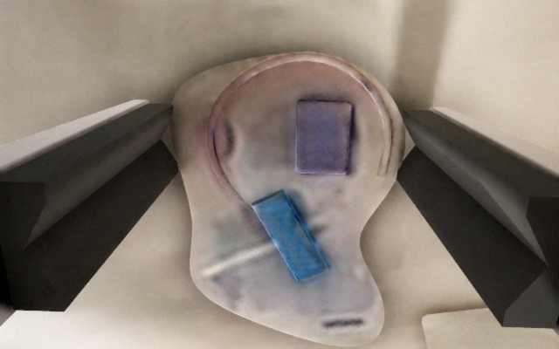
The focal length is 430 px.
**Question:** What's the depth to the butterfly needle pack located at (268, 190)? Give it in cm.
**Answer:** Roughly 12.3 cm

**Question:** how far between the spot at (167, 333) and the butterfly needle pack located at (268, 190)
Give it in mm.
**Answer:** Roughly 80 mm

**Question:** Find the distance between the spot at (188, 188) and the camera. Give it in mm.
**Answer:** Roughly 126 mm

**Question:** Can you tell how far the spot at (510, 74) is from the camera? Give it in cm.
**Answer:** Roughly 12.9 cm

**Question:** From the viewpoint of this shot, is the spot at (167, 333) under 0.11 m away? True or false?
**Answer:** False

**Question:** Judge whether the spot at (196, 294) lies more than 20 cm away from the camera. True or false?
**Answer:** False

